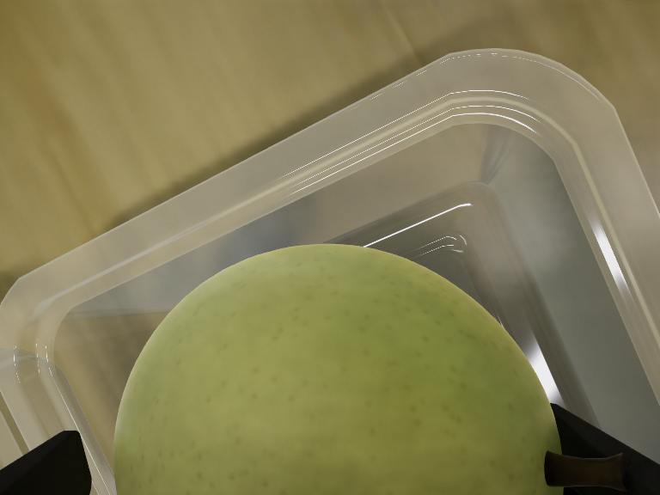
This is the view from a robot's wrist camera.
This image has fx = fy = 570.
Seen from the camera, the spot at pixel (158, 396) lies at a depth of 0.086 meters.
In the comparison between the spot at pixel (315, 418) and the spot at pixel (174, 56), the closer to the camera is the spot at pixel (315, 418).
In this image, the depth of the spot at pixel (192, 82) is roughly 0.146 meters.
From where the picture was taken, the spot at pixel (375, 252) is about 0.101 meters away.
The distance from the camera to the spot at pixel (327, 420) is 0.073 meters.
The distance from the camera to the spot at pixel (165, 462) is 0.081 meters.
